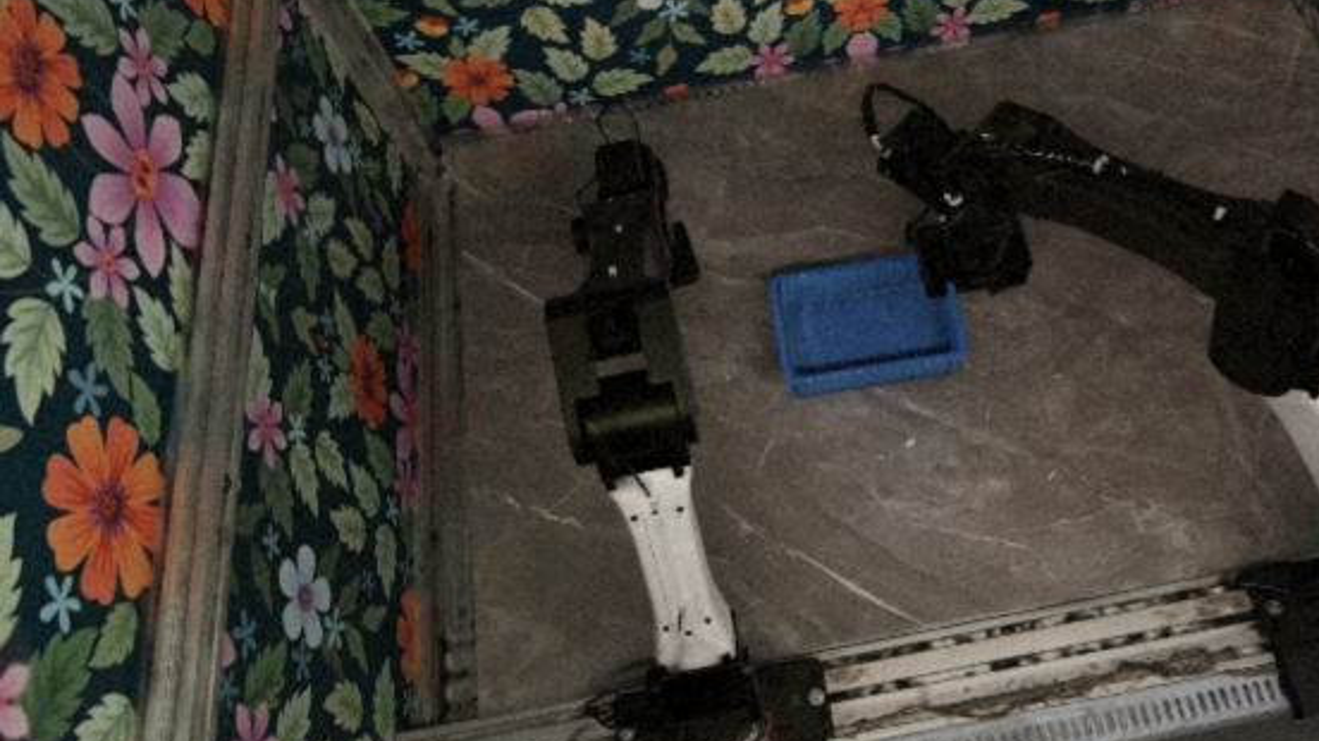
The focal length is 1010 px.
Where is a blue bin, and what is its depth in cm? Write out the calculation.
Position in the image: (837, 340)
Edges: (776, 339), (960, 309)
Apparent size = sqrt((960 - 776)**2 + (339 - 309)**2) = 186 px
Actual size ~ 19.9 cm
Distance from the camera = focal length * actual size / apparent size = 1010 * 19.9 / 186 = 108.1 cm
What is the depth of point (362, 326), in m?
1.109
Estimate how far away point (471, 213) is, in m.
1.272
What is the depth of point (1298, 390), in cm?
74.5
